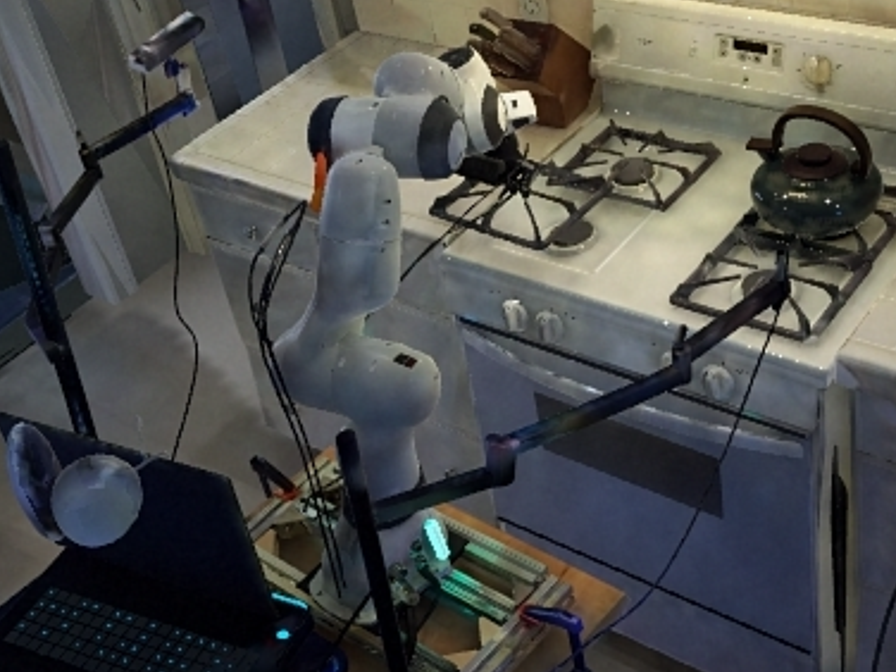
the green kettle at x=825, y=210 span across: 0.7 feet
